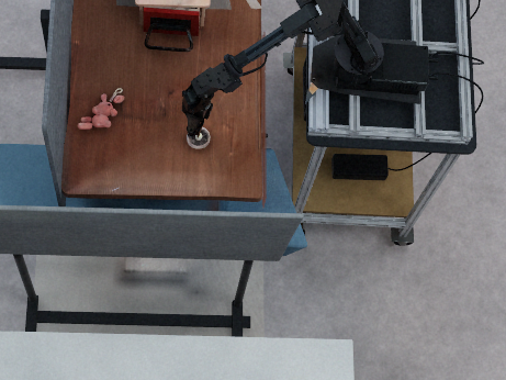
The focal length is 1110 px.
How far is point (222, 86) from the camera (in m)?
2.068
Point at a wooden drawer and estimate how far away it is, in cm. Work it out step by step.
Position in the image: (188, 24)
Edge pixels: (144, 29), (198, 29)
Apparent size = 198 - 144 = 54 px
True size ≈ 11.8 cm
Distance = focal length * true size / apparent size = 1110 * 11.8 / 54 = 242.6 cm
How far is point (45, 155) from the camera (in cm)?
251.0
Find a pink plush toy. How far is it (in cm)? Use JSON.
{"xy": [100, 114], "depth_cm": 230.5}
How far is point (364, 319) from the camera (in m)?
2.910
